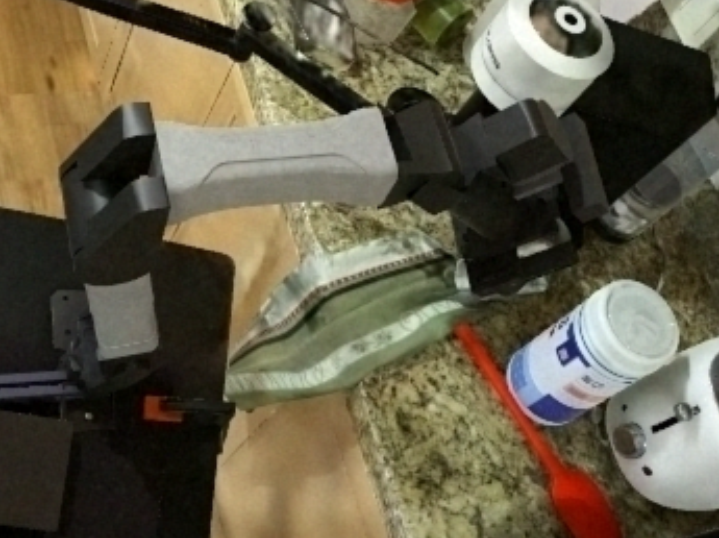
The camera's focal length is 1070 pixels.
### Can you estimate how wide the white container @ (574, 376) actually is?
about 0.11 m

### In this picture, how far from the camera is the white container @ (574, 376)?
about 1.23 m

### What is the direct line distance between the white container @ (574, 376) and the green dish towel @ (369, 290)?
about 0.27 m

